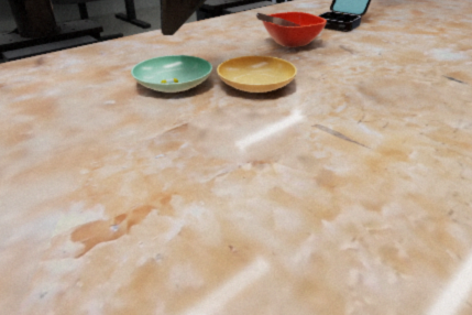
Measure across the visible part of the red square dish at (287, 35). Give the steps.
True size ≈ 8.8 cm
Edges: (266, 29), (322, 29)
Size in pixels = 322 - 266 = 56 px
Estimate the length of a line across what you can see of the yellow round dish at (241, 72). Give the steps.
True size ≈ 9.6 cm
Edges: (217, 73), (295, 73)
Size in pixels = 295 - 217 = 78 px
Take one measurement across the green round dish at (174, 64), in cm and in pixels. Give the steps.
True size ≈ 9.6 cm
Edges: (131, 73), (210, 73)
Size in pixels = 210 - 131 = 79 px
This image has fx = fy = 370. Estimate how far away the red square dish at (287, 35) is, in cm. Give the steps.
Distance = focal length · true size / size in pixels = 370 · 8.8 / 56 = 58.1 cm
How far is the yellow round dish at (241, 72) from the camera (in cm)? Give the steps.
Distance = focal length · true size / size in pixels = 370 · 9.6 / 78 = 45.5 cm
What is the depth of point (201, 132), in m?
0.366
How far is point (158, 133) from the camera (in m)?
0.364
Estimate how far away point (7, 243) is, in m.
0.244
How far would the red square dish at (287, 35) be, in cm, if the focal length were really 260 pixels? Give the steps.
Distance = focal length · true size / size in pixels = 260 · 8.8 / 56 = 40.9 cm
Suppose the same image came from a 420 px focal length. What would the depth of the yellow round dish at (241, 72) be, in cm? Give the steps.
Distance = focal length · true size / size in pixels = 420 · 9.6 / 78 = 51.7 cm
